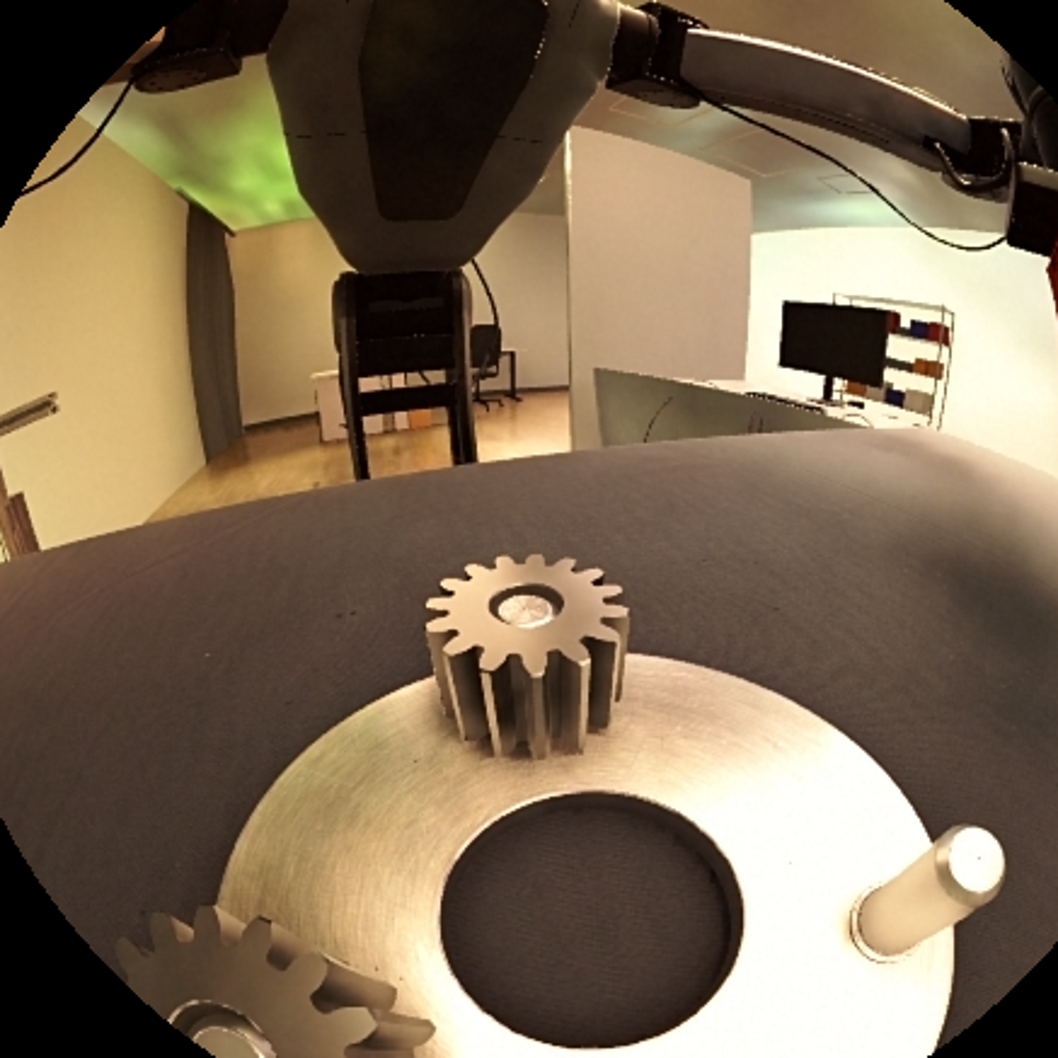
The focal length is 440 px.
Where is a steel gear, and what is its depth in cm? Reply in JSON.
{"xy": [485, 652], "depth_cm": 7.5}
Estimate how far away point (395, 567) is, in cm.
16.7
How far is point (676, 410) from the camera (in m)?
1.61
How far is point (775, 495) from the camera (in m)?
0.25
